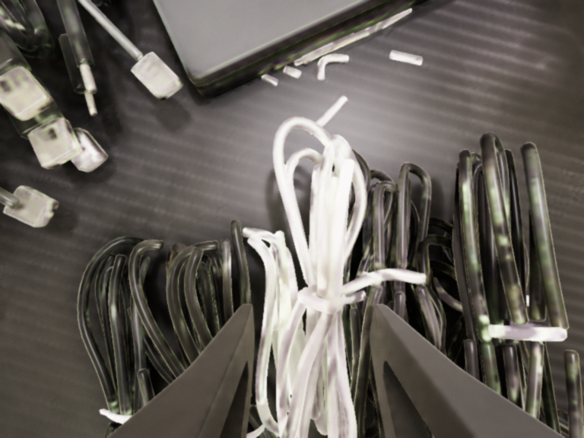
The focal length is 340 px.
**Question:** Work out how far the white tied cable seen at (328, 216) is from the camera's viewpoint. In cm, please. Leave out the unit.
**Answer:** 9.7

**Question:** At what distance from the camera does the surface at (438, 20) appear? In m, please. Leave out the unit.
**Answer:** 0.140

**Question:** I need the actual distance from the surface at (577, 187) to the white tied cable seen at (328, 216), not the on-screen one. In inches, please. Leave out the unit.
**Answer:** 4.5

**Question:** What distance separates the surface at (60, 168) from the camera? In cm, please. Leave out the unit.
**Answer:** 13.8

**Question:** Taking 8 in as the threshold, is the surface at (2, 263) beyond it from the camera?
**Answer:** no

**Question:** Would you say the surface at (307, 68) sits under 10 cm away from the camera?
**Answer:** no

